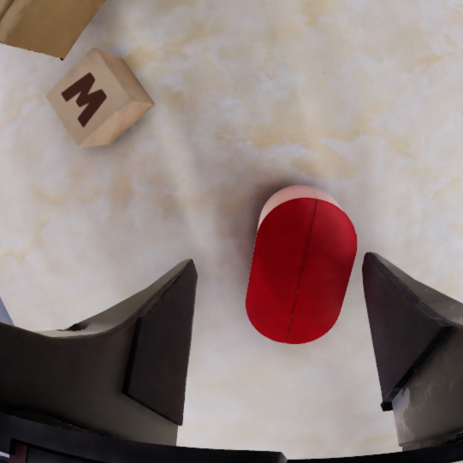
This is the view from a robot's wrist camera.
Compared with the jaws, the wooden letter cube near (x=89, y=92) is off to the left.
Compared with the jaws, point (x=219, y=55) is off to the left.
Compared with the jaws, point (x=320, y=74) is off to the right.
